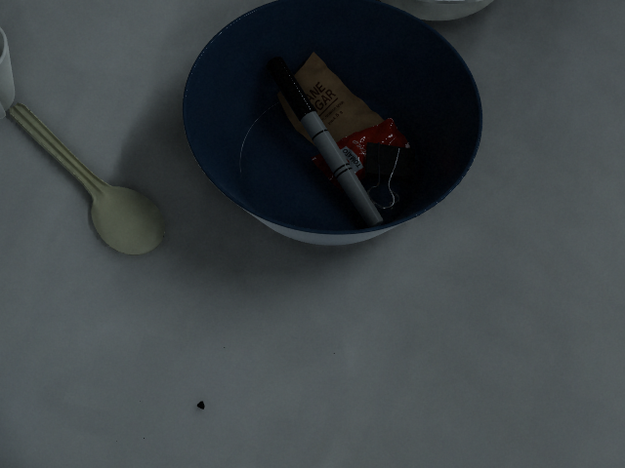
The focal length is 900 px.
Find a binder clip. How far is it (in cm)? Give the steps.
Position in the image: (402, 164)
Opposite edges: (365, 175), (415, 175)
Apparent size = 415 - 365 = 50 px
True size: about 3.2 cm
Distance from the camera = focal length * true size / apparent size = 900 * 3.2 / 50 = 57.6 cm
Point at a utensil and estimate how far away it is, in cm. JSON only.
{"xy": [119, 220], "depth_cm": 54.9}
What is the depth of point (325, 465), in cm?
48.9
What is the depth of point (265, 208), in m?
0.56
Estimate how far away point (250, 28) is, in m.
0.57
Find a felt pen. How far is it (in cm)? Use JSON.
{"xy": [318, 131], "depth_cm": 56.4}
